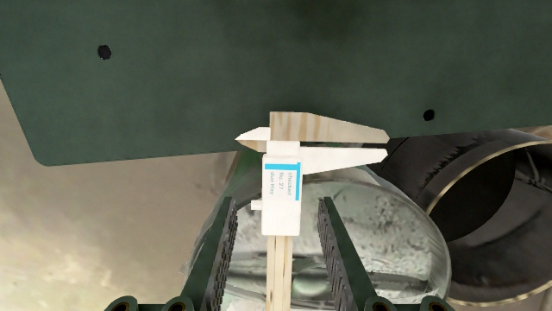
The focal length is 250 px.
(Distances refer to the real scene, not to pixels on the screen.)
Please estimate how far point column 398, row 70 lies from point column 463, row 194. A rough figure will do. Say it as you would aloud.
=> forty-four centimetres
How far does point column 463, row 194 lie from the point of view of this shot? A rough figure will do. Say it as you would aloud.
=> fifty-two centimetres
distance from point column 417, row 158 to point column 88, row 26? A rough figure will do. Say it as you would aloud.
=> forty-seven centimetres
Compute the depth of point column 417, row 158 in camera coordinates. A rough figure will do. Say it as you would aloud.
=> forty-two centimetres
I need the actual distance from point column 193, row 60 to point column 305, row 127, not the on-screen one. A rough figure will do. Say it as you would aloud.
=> twelve centimetres
